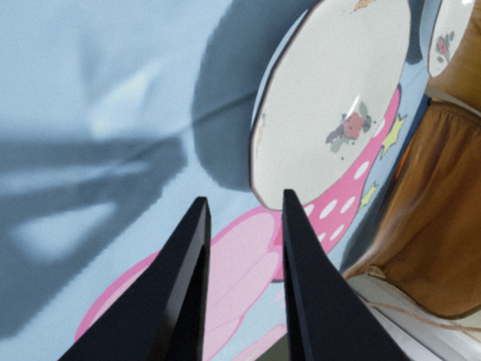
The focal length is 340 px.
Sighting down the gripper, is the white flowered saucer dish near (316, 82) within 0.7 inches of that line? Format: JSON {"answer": false}
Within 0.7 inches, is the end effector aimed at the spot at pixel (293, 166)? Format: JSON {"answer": false}
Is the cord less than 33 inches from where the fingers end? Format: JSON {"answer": true}
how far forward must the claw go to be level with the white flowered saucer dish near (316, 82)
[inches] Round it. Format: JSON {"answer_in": 2}
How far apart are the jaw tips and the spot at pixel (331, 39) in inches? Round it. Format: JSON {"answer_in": 3}
